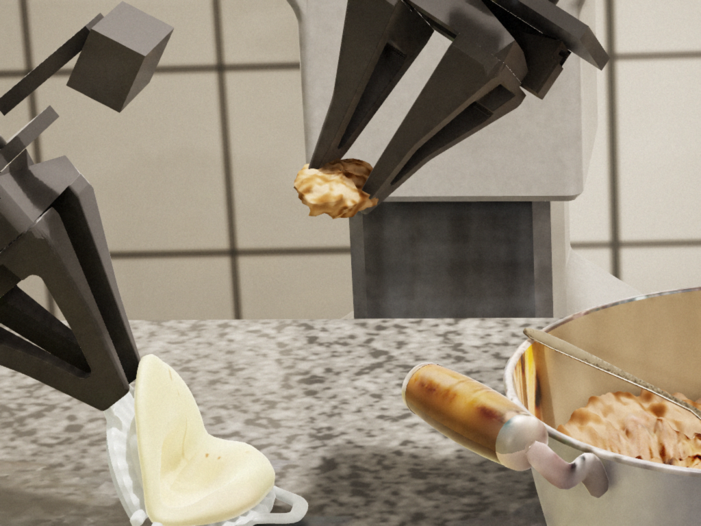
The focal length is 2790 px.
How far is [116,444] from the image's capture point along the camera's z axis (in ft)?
3.461

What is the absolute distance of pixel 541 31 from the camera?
1074mm

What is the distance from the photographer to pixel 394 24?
1.031 meters

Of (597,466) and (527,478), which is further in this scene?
(527,478)

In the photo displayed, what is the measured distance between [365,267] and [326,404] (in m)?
0.502

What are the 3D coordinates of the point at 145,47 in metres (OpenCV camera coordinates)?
(-0.074, -0.078, 1.015)

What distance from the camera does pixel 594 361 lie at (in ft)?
3.326

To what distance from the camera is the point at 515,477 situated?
1.111m

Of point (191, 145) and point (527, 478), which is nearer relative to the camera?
point (527, 478)

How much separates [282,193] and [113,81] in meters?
2.037

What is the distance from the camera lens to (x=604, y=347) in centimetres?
105.6

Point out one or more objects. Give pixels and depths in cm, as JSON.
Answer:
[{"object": "metal spoon", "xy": [563, 349], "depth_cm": 101.8}, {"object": "yellow dough round", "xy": [177, 492], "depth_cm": 108.7}]

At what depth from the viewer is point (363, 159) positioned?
1.653 m

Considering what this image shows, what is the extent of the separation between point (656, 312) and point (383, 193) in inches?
4.50

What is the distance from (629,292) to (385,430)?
0.897m

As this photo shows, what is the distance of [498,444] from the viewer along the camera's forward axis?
0.896 m

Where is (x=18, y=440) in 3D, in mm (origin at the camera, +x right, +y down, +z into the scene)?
(-140, 75, 1173)
